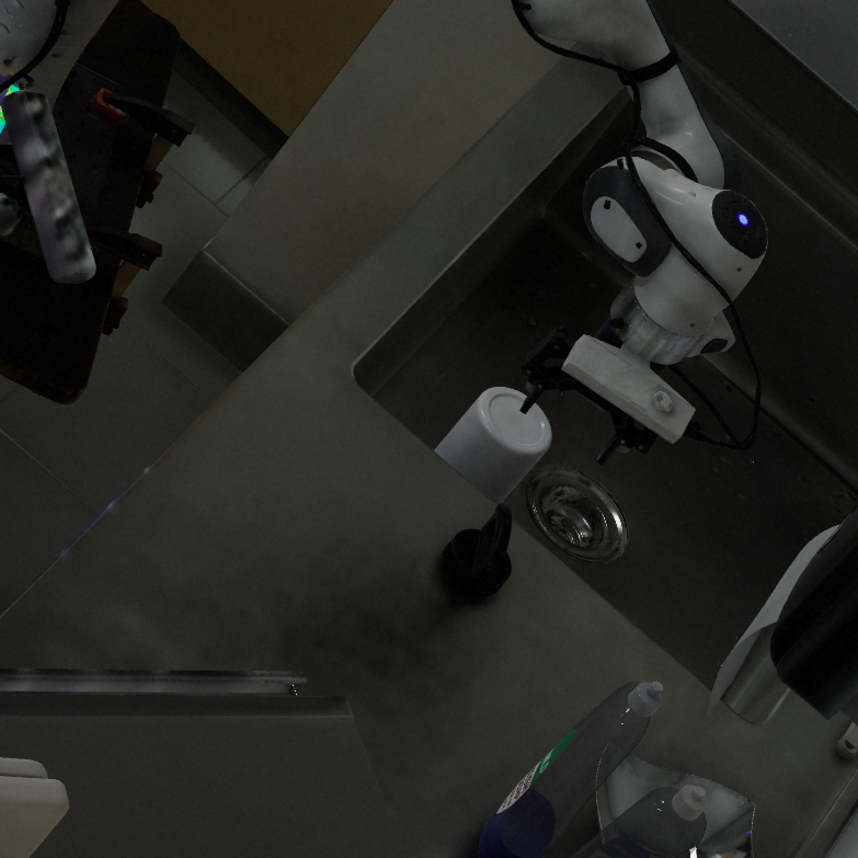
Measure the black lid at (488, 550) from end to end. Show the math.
Real size ≈ 7.8 cm
Opposite edges: (456, 583), (511, 528)
Apparent size = √((511 − 456)² + (583 − 528)²) = 78 px
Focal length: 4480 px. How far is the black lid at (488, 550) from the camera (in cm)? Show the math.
Distance = focal length × real size ÷ apparent size = 4480 × 7.8 ÷ 78 = 448.0 cm
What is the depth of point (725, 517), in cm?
516.0
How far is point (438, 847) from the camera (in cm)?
420.4
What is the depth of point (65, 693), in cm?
406.5
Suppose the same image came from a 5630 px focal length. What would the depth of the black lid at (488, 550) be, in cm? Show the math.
Distance = focal length × real size ÷ apparent size = 5630 × 7.8 ÷ 78 = 563.0 cm
